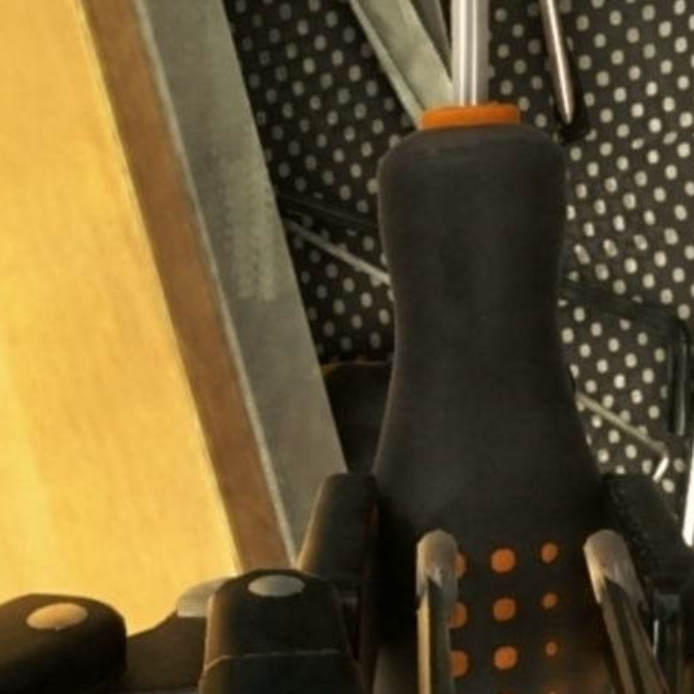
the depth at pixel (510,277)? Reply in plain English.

It's 15.1 cm away.

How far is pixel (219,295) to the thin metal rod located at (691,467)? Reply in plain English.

Around 13.9 cm, point to point.

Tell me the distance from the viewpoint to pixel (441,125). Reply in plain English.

15.3 cm from the camera.

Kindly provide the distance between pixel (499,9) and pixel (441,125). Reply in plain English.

About 16.8 cm, straight-line.

